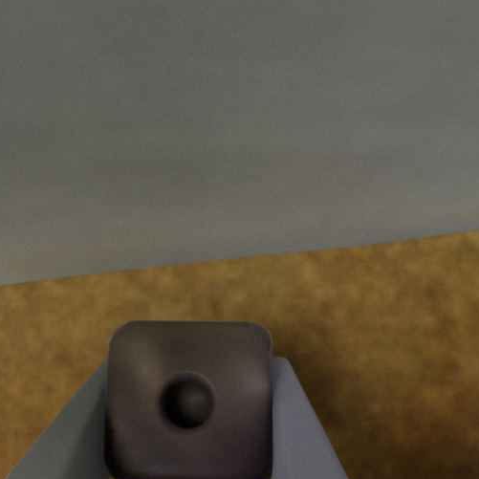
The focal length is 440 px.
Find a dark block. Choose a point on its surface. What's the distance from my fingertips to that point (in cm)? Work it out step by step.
Where the fingertips would meet: at (196, 386), depth ≈ 10.9 cm
Dark block: at (213, 377), depth ≈ 8.8 cm
Forward = object depth - fingertip depth = 8.8 - 10.9 = -2.1 cm
Right of the fingertips ≈ 0.6 cm
Down from the fingertips ≈ -0.7 cm
Distance = sqrt(forward^2 + right^2 + down^2) = sqrt((-2.1)^2 + 0.6^2 + (-0.7)^2) = 2.3 cm
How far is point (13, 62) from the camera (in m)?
0.07
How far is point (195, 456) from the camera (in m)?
0.08
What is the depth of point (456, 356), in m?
0.18
